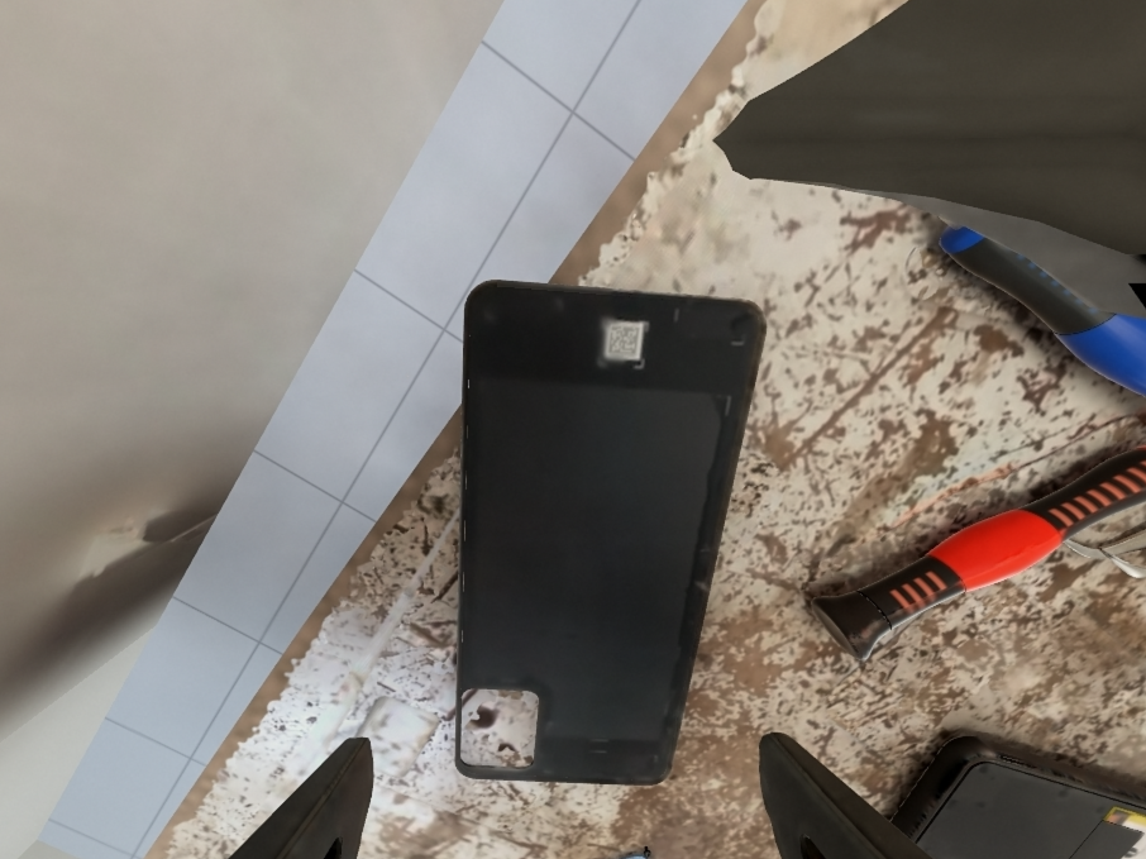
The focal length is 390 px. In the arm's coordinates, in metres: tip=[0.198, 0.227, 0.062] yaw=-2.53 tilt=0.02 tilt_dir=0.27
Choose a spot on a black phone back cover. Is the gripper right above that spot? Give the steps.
Black phone back cover: pixel (579, 395)
Where the gripper would land: (559, 645)
Error right in the picture ≈ 0.003 m
Error up in the picture ≈ 0.075 m
Picture right, in the arm's axes = (cos(yaw), sin(yaw)) = (cos(-2.53), sin(-2.53)) = (-0.819, -0.574)
Picture up, in the arm's axes = (-sin(yaw), cos(yaw)) = (0.574, -0.819)
Move = error right × picture right + error up × picture up = 0.003 × (-0.819, -0.574) + 0.075 × (0.574, -0.819) = (0.041, -0.063) m
Target = tip + move = (0.198, 0.227) + (0.041, -0.063) = (0.239, 0.164) m
Distance to move = √(0.041² + (-0.063)²) = 0.075 m
Lined up (within 0.02 m)? 0.075 ≥ 0.02, so no
